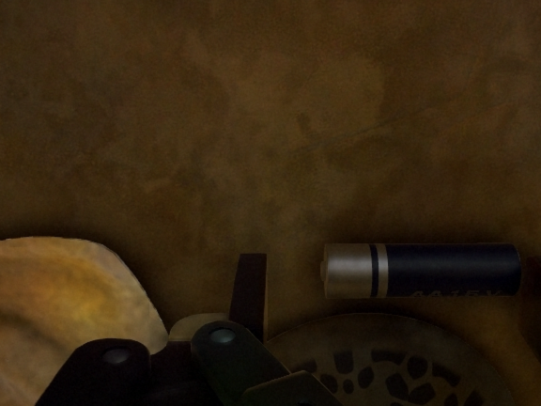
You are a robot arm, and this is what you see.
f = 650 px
1. Okay, how far behind the spot at pixel (69, 379) does the spot at pixel (530, 58) sit (centimetres)? Digits only.
5.3
2. Okay, how far behind the spot at pixel (234, 304) does the spot at pixel (516, 139) sit (centimetres)? Digits only.
3.0
3. How much distance separates the camera from the battery seen at (343, 278) (centimetres)? Digits only.
16.2
4. how far apart the battery seen at (343, 278) and the spot at pixel (234, 304)
I need it in centimetres. Digits only.
3.6
5. Checking: how far is the spot at pixel (515, 304) from my camera right now (centimetres)? Digits only.
17.9
